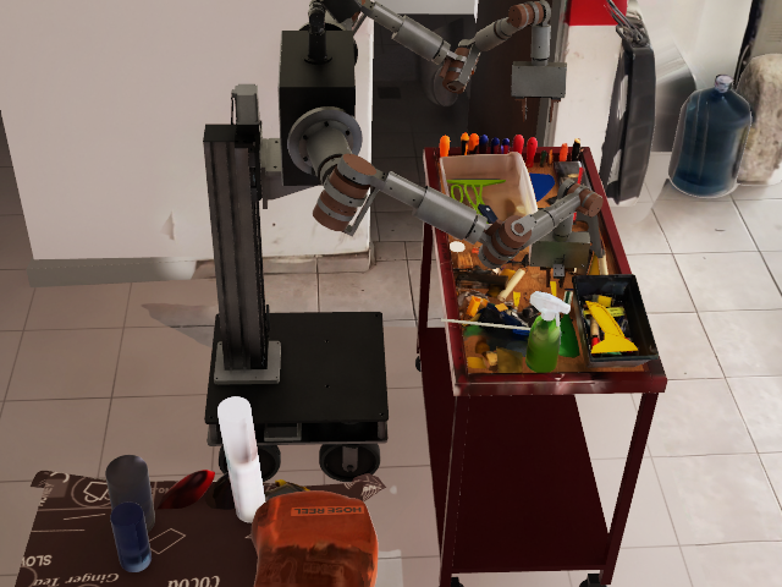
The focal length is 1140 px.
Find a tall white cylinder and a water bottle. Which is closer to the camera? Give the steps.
Tall white cylinder: pixel (241, 411), depth ≈ 223.5 cm
Water bottle: pixel (714, 135), depth ≈ 458.9 cm
Comparison: 223.5 < 458.9
Closer to the camera: tall white cylinder
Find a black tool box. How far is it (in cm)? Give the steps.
Location: (642, 336)
Edges: (577, 326), (646, 313)
Span in pixels = sqrt((646 - 577)^2 + (326 - 313)^2) = 70 px
Actual span ≈ 16.6 cm
Distance from the camera = focal length * actual span / span in pixels = 1140 * 16.6 / 70 = 270.3 cm
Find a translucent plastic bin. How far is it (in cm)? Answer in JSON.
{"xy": [524, 204], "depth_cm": 322.3}
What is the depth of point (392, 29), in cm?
312.3
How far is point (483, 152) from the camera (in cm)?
333.1
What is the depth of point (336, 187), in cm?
243.7
